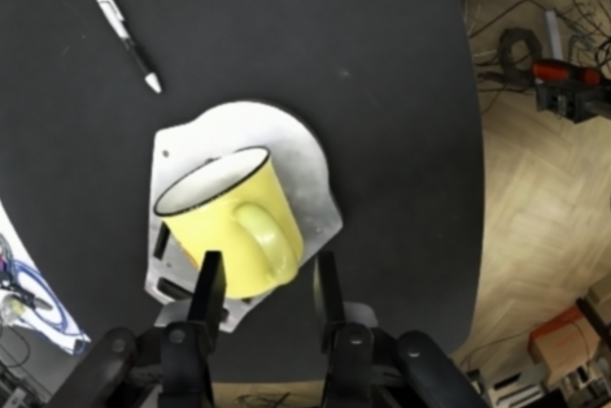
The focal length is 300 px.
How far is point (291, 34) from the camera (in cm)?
22.6
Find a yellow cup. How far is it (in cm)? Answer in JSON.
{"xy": [257, 256], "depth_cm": 19.2}
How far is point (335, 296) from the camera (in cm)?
9.8
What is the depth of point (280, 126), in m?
0.238
